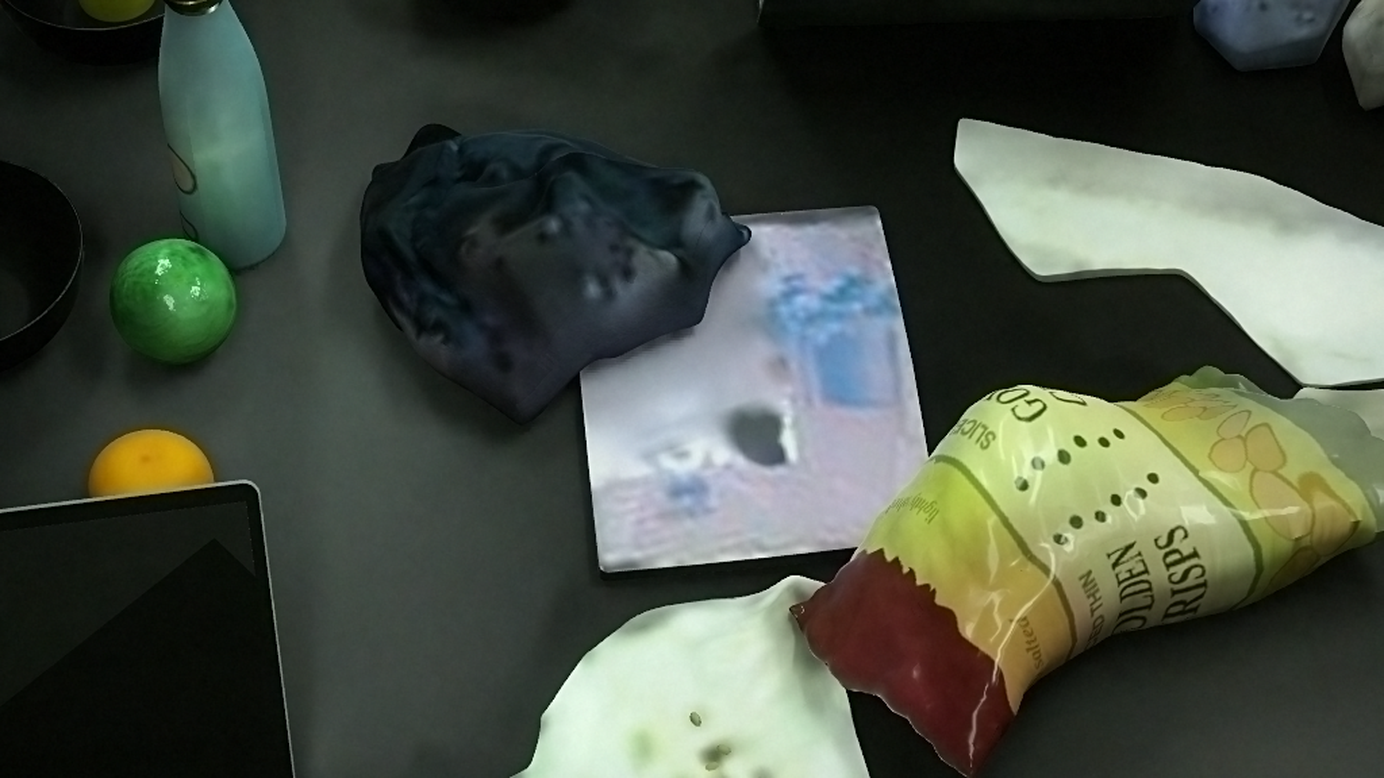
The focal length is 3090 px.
The width of the green ball is 0.08m.
Side to side, the width of the dark blue cloth is about 0.19m.
The light blue bottle at (220, 215) is at a depth of 2.02m.
